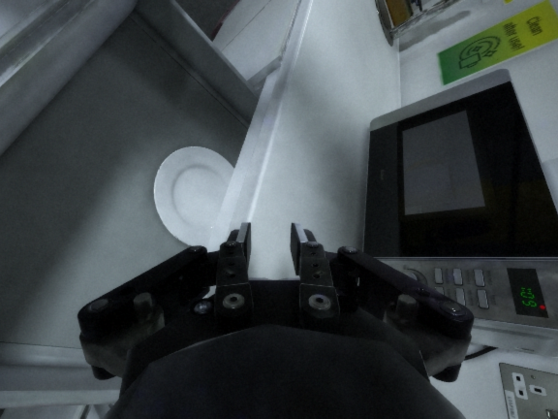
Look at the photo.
Q: From the camera's point of view, which is nearer: the microwave at (504, 234) or the wall socket at (542, 384)? Reply in plain English.
A: Comparing the microwave at (504, 234) and the wall socket at (542, 384), the smaller distance from the camera belongs to the microwave.
Q: Which is closer to where the photo was taken from, the spot at pixel (476, 371) or the spot at pixel (63, 113)? Reply in plain English.
A: The nearer to the camera, of the spot at pixel (476, 371) and the spot at pixel (63, 113), is the spot at pixel (63, 113).
Q: Is the spot at pixel (401, 0) nearer to the camera than the spot at pixel (381, 221), or the other way round? Reply in plain English.
A: Of the spot at pixel (401, 0) and the spot at pixel (381, 221), the one nearer the lens is the spot at pixel (381, 221).
Q: Which is at less depth: the spot at pixel (455, 394) or the spot at pixel (530, 141)? Reply in plain English.
A: The spot at pixel (455, 394) and the spot at pixel (530, 141) differ in depth, and the closer of them is the spot at pixel (530, 141).
Q: In this picture, how far from the camera is the spot at pixel (334, 146) in centimetres? A rough figure will do. Reply in plain English.
A: The estimated depth of the spot at pixel (334, 146) from the camera is 44 cm.
Q: Using depth, how far is the microwave at (504, 234) from the spot at pixel (401, 0) in centimetres? A rough figure will do. Reply in plain English.
A: The microwave at (504, 234) and the spot at pixel (401, 0) sit about 120 cm from each other.
Q: Distance of the wall socket at (542, 384) relative to the spot at pixel (530, 141) in centimetres? A rough figure will do. Reply in plain English.
A: Straight-line distance, the spot at pixel (530, 141) to the wall socket at (542, 384): 44 cm.
